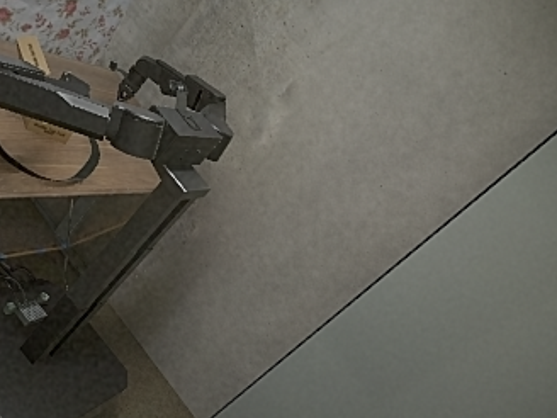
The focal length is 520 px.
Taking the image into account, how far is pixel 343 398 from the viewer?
2252 millimetres

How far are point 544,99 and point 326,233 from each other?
0.93m

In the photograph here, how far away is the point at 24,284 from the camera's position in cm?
211.8

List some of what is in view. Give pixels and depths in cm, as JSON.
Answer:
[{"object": "belt", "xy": [80, 175], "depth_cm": 181.8}]

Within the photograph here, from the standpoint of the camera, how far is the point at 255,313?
241.8cm

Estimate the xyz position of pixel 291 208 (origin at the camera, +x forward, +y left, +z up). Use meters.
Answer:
(2.335, -0.055, -0.017)

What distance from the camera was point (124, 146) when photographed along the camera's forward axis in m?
1.38

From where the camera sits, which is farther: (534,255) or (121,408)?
(121,408)

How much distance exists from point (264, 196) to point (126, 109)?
3.531ft

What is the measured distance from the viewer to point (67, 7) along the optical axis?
2.25 metres

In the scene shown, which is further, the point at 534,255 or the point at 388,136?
the point at 388,136

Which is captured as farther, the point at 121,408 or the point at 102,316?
the point at 102,316

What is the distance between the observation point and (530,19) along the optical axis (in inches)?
77.59

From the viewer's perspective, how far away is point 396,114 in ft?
7.07

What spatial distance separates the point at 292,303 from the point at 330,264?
0.843 feet

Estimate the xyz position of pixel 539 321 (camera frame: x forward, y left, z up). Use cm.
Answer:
(195.1, -99.7, -44.2)

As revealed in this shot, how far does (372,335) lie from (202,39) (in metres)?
1.49

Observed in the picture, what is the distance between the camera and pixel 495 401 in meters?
2.01
